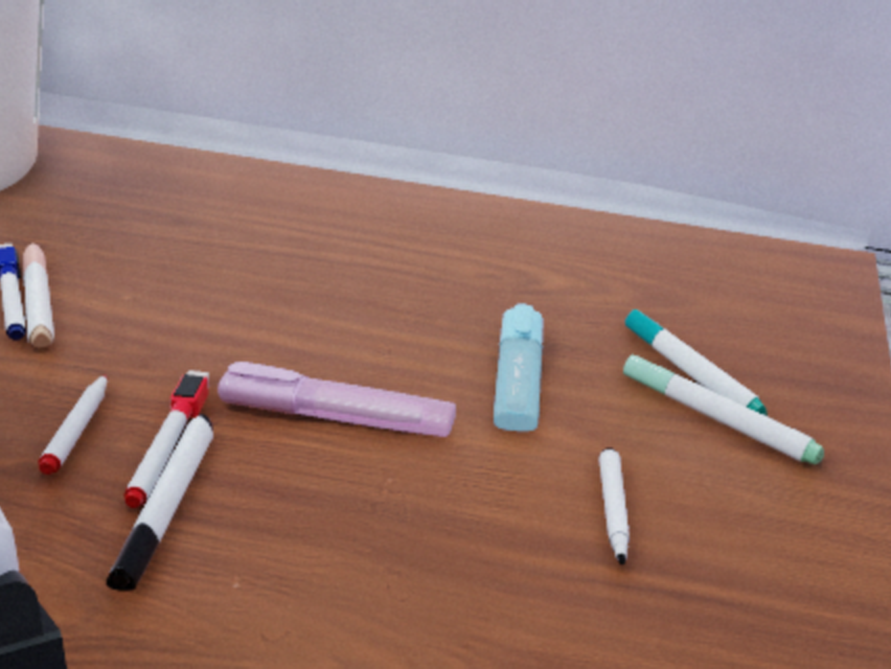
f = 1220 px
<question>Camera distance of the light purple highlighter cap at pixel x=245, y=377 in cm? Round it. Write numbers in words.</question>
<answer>Sixty-two centimetres.</answer>
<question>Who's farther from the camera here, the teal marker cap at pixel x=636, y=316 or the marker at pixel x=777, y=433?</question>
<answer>The teal marker cap.</answer>
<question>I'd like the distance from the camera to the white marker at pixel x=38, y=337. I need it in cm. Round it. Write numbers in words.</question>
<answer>Sixty-five centimetres.</answer>
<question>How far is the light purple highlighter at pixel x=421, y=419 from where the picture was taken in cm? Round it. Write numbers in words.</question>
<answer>Sixty centimetres.</answer>
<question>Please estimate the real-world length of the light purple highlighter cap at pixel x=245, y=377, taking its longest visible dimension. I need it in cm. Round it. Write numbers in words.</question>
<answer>Four centimetres.</answer>
